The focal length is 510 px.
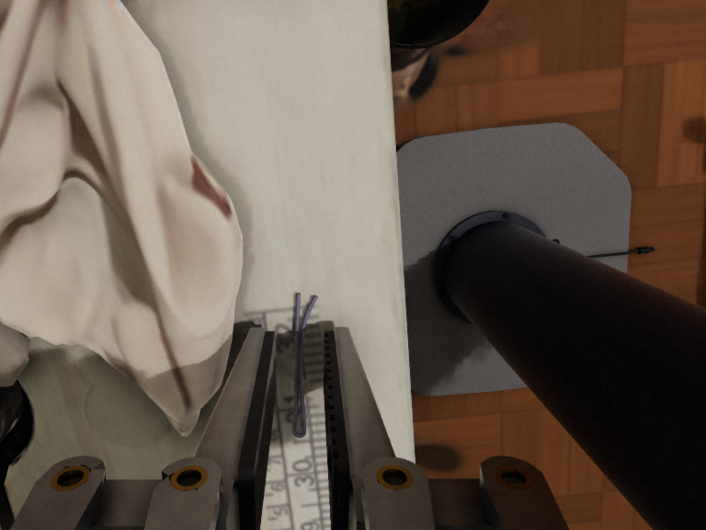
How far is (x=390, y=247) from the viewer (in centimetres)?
16.0

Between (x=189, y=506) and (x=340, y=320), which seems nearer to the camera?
(x=189, y=506)

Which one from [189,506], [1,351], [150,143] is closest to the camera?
[189,506]

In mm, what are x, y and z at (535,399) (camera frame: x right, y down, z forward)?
(363, 271, 1070)

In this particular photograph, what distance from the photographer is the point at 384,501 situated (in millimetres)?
80

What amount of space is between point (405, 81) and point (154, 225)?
2.738 ft

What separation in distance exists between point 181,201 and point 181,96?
35 millimetres

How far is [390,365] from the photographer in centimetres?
17.0

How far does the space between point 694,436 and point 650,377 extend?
63 mm

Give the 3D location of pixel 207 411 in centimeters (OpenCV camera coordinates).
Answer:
(-4.9, 4.9, 16.8)

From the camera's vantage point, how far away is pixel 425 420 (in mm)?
1059

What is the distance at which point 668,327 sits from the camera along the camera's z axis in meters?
0.46

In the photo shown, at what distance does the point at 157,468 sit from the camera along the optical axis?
0.17 m

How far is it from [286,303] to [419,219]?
77.7cm

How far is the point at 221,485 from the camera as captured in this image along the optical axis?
0.08m

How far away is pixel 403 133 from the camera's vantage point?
910mm

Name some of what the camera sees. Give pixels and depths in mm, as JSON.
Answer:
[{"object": "thin purple-grey strands", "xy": [298, 374], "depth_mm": 165}]

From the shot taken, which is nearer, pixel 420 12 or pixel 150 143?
pixel 150 143
